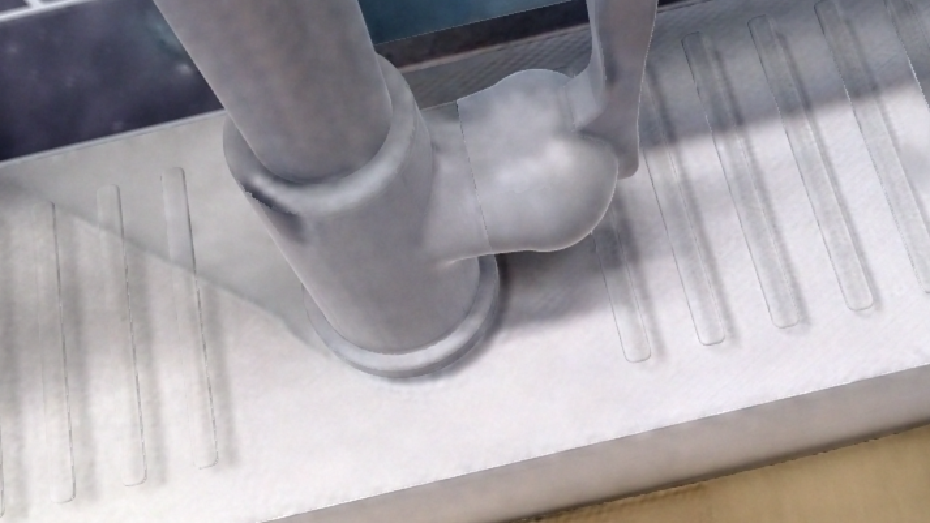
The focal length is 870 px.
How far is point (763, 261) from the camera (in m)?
0.216
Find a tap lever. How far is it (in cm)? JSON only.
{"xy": [565, 172], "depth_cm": 16.5}
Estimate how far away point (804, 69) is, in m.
0.231
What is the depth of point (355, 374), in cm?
21.5
